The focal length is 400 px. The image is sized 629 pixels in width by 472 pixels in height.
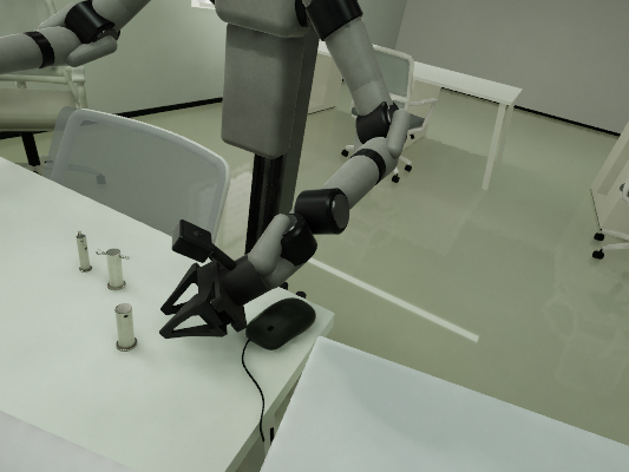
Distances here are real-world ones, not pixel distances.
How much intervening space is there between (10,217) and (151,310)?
0.36 m

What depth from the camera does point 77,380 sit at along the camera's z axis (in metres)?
0.48

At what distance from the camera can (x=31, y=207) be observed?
769mm

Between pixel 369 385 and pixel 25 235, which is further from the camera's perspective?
pixel 25 235

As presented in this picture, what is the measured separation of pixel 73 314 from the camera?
56.6 centimetres

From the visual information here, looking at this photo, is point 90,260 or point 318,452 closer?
point 318,452

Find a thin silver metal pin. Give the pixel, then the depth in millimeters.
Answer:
[85,268], 640 millimeters

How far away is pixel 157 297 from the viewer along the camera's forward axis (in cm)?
62.2

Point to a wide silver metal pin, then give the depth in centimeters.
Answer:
[126, 328], 51.2 centimeters

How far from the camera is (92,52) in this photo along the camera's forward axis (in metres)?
0.83

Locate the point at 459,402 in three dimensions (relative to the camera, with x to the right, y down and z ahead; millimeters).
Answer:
(128, 147, 349)

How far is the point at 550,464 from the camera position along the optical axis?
1.019ft

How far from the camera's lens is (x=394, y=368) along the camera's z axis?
371 millimetres

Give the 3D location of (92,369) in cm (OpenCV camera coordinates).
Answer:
(-27.4, 16.5, 49.8)

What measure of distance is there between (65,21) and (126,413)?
2.562ft

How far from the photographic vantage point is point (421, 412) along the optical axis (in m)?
0.33

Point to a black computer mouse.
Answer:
(295,319)

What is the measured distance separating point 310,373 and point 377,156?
41.4cm

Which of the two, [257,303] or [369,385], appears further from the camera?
[257,303]
